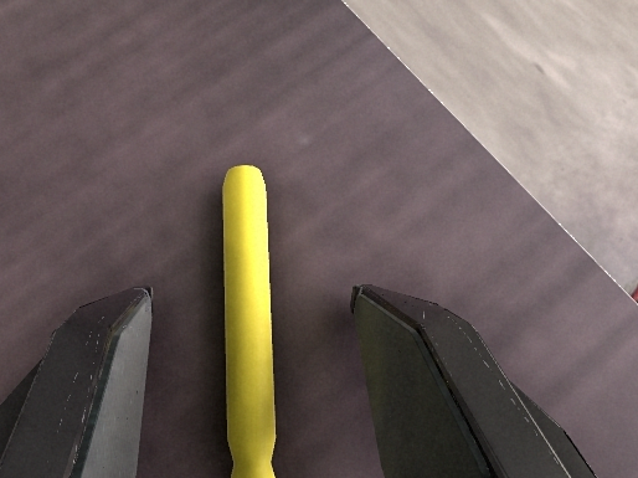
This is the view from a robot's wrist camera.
pre-approach gripper alignment for the point at <293, 255>:
right 8 millimeters, then up 4 millimeters
the point at <196, 206> distance (gripper tips):
22 millimeters
left/right shift for the point at <283, 200>:
right 7 millimeters
TCP vertical move in camera frame for the point at <283, 200>:
up
